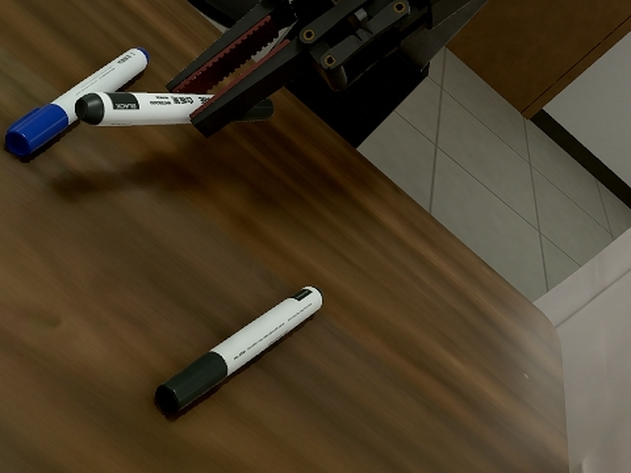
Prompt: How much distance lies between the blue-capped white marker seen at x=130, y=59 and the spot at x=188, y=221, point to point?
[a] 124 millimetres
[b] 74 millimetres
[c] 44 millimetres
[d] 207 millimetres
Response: a

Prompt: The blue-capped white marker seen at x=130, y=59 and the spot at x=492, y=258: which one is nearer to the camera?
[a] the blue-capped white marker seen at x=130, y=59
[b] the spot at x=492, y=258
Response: a

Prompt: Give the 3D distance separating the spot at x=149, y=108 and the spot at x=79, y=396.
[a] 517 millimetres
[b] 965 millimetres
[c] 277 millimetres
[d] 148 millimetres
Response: d

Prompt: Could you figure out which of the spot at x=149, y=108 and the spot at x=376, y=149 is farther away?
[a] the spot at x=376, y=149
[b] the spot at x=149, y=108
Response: a

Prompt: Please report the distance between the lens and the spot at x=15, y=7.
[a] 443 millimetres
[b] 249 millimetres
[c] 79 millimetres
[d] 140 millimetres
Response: a

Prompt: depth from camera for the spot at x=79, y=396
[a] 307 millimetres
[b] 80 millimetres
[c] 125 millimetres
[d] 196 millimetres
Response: a

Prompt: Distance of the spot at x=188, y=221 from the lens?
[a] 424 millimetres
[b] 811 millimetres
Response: a

